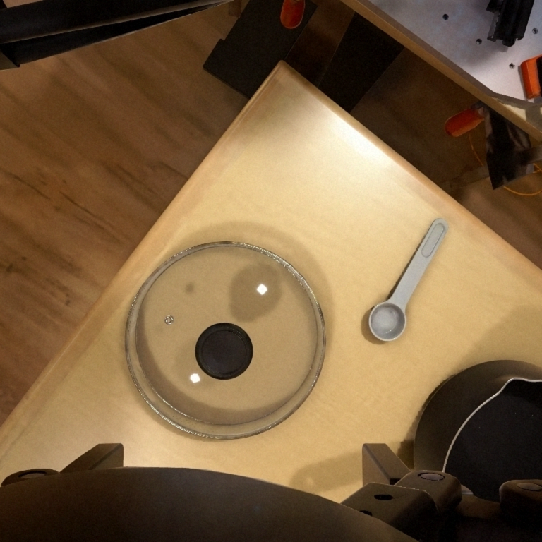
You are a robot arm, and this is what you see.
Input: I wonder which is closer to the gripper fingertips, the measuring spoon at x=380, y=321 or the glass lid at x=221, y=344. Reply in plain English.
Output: Between the measuring spoon at x=380, y=321 and the glass lid at x=221, y=344, my fingertips are closest to the glass lid.
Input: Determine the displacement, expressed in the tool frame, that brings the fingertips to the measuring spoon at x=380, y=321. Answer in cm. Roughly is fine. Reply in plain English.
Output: The hand-frame displacement from the fingertips to the measuring spoon at x=380, y=321 is 13 centimetres right, 4 centimetres up and 41 centimetres forward.
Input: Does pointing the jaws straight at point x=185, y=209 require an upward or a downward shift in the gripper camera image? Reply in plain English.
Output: In image space, the end effector points at point x=185, y=209 after moving up.
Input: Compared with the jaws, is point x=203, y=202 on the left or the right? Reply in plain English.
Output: To grasp point x=203, y=202, the jaws have to slide left.
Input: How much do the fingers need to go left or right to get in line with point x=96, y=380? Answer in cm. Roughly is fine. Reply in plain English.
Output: The left/right displacement of point x=96, y=380 relative to the tool tip is 18 centimetres left.
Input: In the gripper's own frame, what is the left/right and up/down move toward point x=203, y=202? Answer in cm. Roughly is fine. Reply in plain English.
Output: The alignment correction needed for point x=203, y=202 in the end effector's frame is 6 centimetres left and 17 centimetres up.
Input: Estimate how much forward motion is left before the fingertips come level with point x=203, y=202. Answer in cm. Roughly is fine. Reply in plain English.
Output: Point x=203, y=202 lies ahead of the gripper tips, along the gripper axis, by 38 centimetres.
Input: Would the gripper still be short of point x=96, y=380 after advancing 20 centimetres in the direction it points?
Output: yes
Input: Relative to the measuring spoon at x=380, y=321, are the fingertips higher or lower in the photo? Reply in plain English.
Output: In the photo, the fingertips appear lower than the measuring spoon at x=380, y=321.
